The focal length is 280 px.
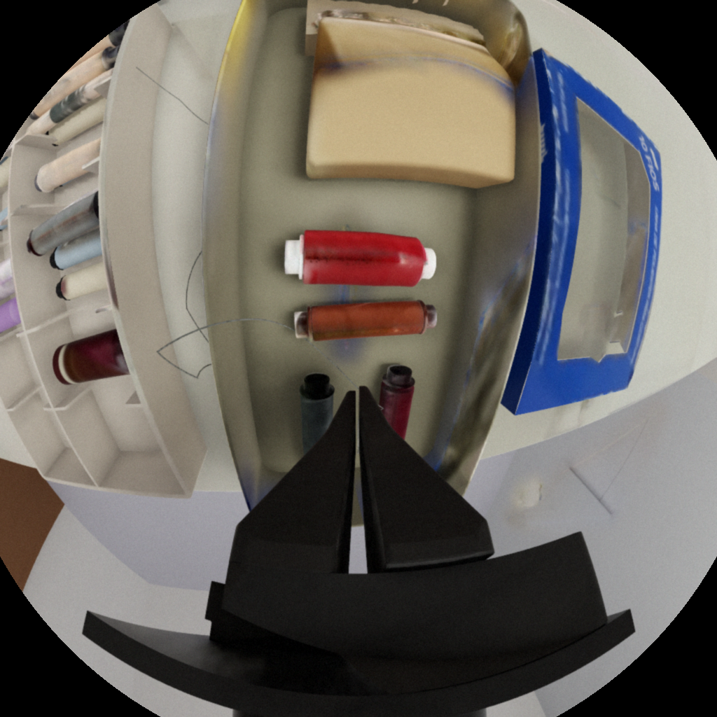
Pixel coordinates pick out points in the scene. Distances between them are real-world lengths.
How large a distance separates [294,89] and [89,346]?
0.138 m

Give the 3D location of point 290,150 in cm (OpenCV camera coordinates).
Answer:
(-2.8, -8.5, 9.2)

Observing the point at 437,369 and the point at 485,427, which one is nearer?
the point at 485,427

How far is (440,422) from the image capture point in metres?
0.161

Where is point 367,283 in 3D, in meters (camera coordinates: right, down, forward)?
(0.003, -0.028, 0.105)

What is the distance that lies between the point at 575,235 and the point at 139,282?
185 mm

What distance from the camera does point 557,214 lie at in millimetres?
86

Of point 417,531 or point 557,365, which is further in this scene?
point 557,365

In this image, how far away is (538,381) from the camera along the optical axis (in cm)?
12.0

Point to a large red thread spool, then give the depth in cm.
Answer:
(358, 256), 9.5 cm

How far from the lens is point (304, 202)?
0.102 m

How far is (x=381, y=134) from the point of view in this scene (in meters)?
0.072

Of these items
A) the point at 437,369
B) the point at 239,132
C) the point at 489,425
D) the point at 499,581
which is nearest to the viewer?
the point at 499,581

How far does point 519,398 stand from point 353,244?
10.5 cm

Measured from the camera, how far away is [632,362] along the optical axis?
0.142 meters

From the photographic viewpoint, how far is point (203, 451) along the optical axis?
0.135 metres

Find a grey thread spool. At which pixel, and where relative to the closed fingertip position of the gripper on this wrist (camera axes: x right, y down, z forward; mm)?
[80, 211], offset (-105, -73, -56)

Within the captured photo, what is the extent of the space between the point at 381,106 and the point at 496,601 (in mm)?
131

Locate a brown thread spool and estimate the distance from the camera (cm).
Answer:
(358, 321), 11.1 cm

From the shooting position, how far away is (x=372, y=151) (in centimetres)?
7.5
